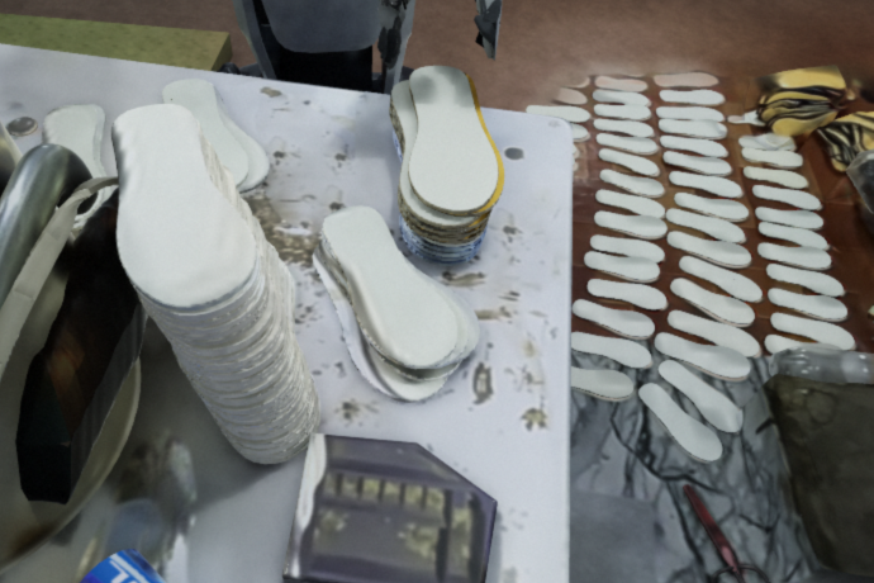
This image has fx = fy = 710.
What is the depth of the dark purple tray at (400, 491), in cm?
46.3
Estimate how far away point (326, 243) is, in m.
0.593
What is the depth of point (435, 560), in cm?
44.5
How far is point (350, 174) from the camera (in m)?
0.672
